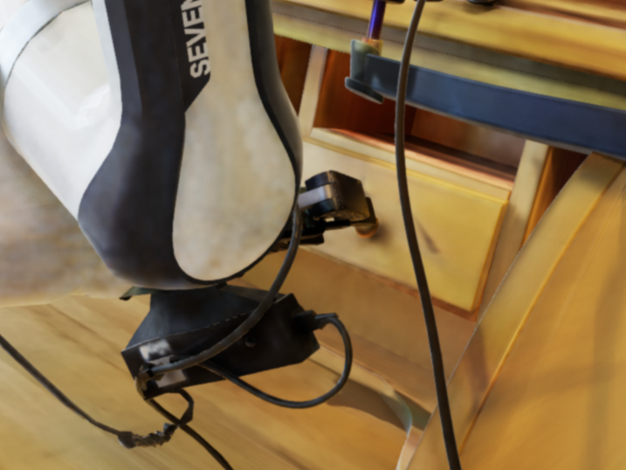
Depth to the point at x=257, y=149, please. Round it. Roughly 33 cm
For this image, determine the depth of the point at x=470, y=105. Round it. Roughly 47 cm
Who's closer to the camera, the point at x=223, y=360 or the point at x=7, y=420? The point at x=223, y=360
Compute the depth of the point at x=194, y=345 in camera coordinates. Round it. Roughly 50 cm
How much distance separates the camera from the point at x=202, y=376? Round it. Roughly 51 cm
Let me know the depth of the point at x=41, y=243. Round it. Roughly 41 cm
